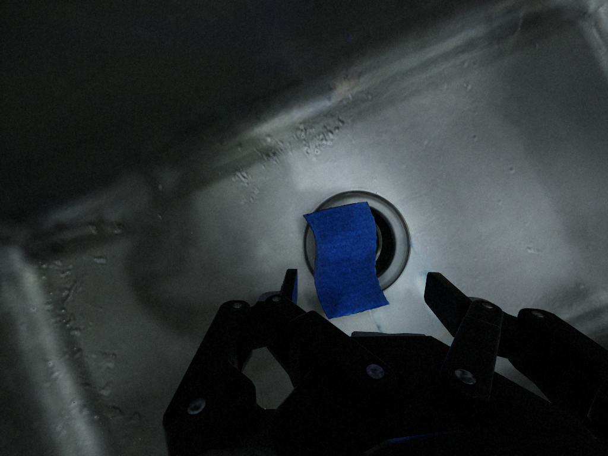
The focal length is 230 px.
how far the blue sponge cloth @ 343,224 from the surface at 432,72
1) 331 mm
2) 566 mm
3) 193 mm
3
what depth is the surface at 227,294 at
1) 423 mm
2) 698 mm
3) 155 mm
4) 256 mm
4
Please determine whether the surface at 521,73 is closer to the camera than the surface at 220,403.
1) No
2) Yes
1
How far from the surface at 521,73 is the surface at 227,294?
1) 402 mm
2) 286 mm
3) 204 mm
1
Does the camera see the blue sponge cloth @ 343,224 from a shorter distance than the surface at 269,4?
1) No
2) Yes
1
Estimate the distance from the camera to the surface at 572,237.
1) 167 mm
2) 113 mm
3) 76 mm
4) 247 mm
4
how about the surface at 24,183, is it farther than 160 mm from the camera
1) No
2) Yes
2
